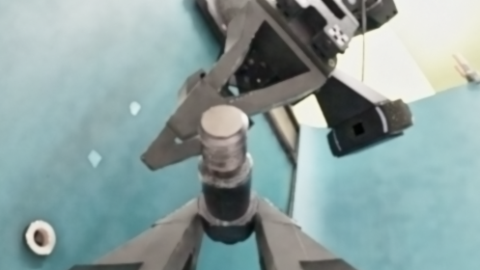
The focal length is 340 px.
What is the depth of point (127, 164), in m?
0.339
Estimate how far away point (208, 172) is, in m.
0.090
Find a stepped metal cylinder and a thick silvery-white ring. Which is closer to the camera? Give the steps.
Stepped metal cylinder: pixel (218, 197), depth ≈ 9.2 cm
Thick silvery-white ring: pixel (36, 226), depth ≈ 21.6 cm
Compare the depths: 9.2 < 21.6
Closer to the camera: stepped metal cylinder
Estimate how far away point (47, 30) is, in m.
0.276
